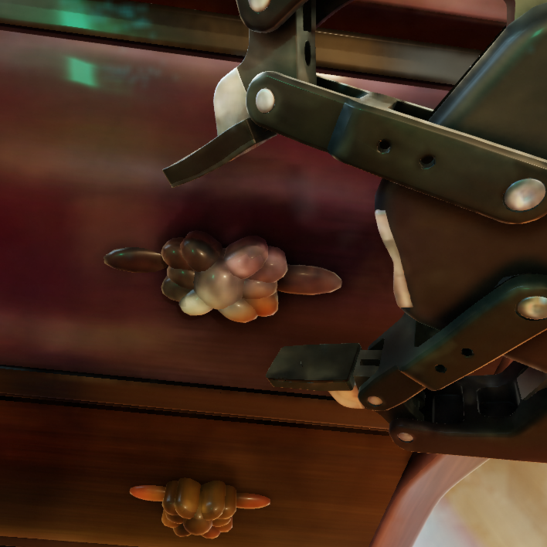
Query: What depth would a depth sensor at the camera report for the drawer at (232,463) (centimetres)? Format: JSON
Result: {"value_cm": 26.4}
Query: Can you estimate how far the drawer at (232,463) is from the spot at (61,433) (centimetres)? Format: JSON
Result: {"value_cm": 15.0}
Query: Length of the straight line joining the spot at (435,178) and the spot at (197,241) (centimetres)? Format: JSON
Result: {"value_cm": 10.8}
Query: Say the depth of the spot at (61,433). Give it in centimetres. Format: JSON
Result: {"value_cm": 23.3}
